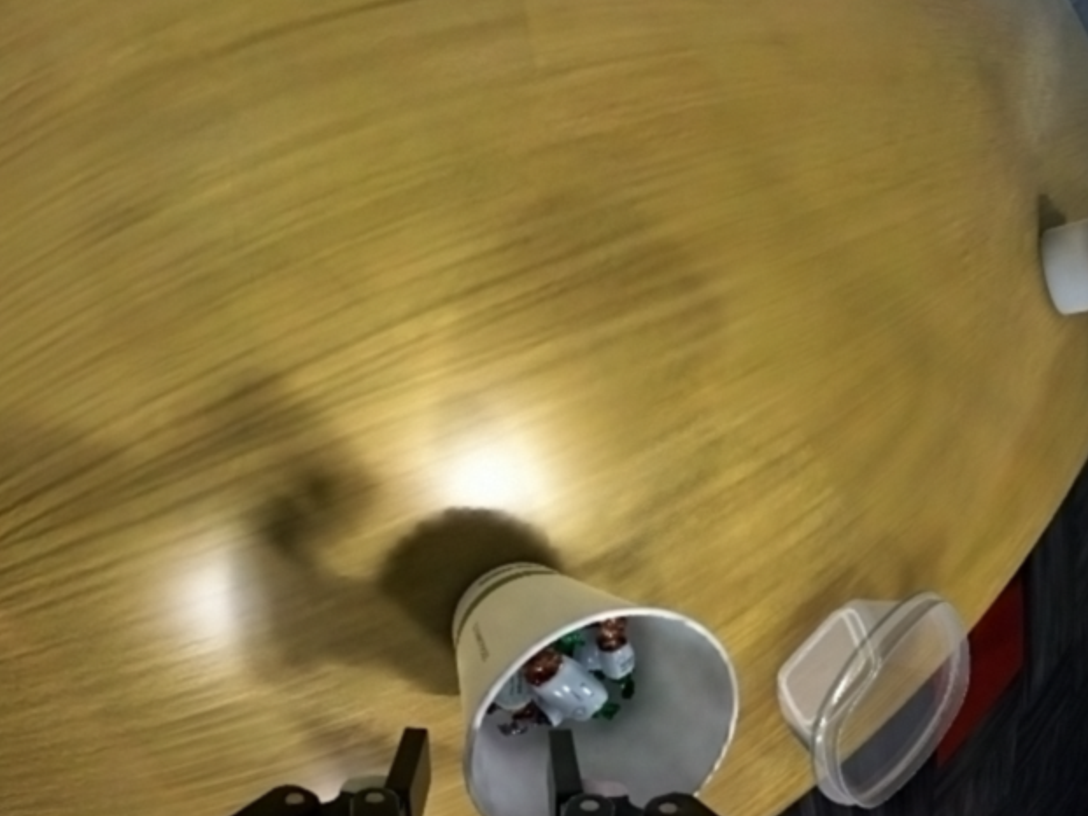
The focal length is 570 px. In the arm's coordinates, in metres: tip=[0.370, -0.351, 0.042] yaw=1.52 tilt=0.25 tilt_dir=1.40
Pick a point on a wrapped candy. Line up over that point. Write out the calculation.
Wrapped candy: pixel (577, 696)
Going straight down, the gripper lands at: (465, 697)
Error right in the picture ~ 0.039 m
Error up in the picture ~ 0.004 m
Picture right, in the arm's axes = (cos(yaw), sin(yaw)) = (cos(1.52), sin(1.52)) = (0.051, 0.999)
Picture up, in the arm's axes = (-sin(yaw), cos(yaw)) = (-0.999, 0.051)
Move = error right * picture right + error up * picture up = 0.039 * (0.051, 0.999) + 0.004 * (-0.999, 0.051) = (-0.002, 0.039) m
Goal = tip + move = (0.370, -0.351) + (-0.002, 0.039) = (0.368, -0.312) m
Length of the move = sqrt((-0.002)**2 + 0.039**2) = 0.039 m
Lined up before moving (within 0.02 m)? 0.039 >= 0.02, so no
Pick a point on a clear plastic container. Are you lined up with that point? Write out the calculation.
Clear plastic container: pixel (859, 713)
Going straight down, the gripper lands at: (465, 697)
Error right in the picture ~ 0.255 m
Error up in the picture ~ -0.088 m
Picture right, in the arm's axes = (cos(yaw), sin(yaw)) = (cos(1.52), sin(1.52)) = (0.051, 0.999)
Picture up, in the arm's axes = (-sin(yaw), cos(yaw)) = (-0.999, 0.051)
Move = error right * picture right + error up * picture up = 0.255 * (0.051, 0.999) + (-0.088) * (-0.999, 0.051) = (0.101, 0.250) m
Goal = tip + move = (0.370, -0.351) + (0.101, 0.250) = (0.471, -0.101) m
Length of the move = sqrt(0.101**2 + 0.250**2) = 0.270 m
Lined up (within 0.02 m)? 0.270 >= 0.02, so no
